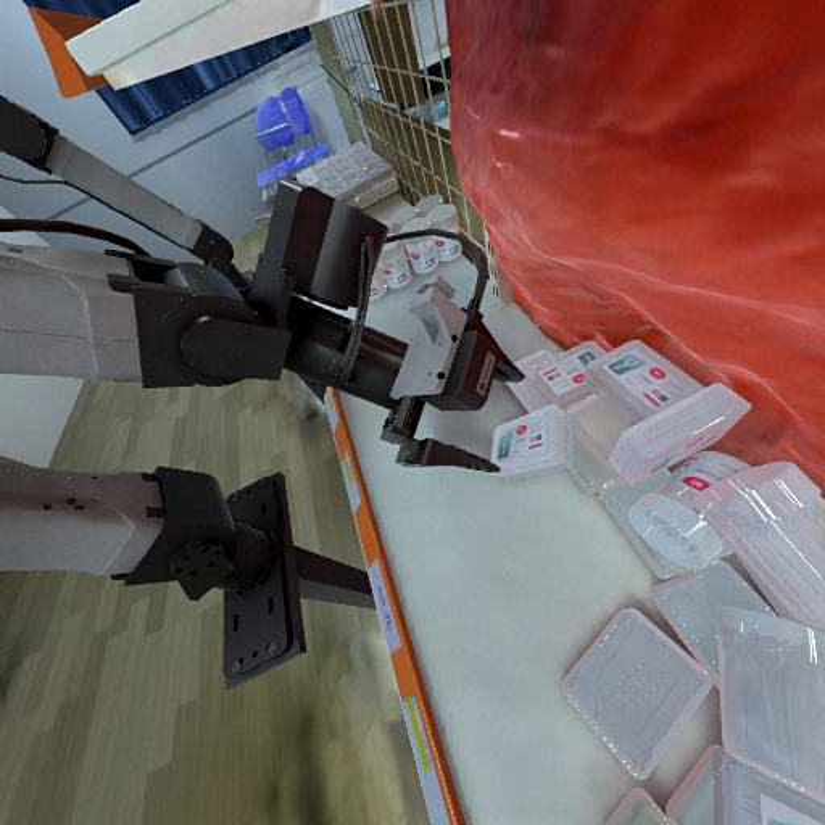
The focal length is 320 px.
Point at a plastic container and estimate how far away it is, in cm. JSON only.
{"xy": [727, 616], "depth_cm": 19.9}
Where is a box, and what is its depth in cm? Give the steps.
Pixel: (621, 672)
Edge pixels: (597, 735), (676, 643)
Size in the image = sqrt((676 - 597)**2 + (735 - 643)**2) = 121 px
True size ~ 8.1 cm
Distance = focal length * true size / size in the image = 320 * 8.1 / 121 = 21.4 cm
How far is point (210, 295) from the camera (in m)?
0.171
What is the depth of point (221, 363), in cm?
18.7
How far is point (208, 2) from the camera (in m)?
0.217
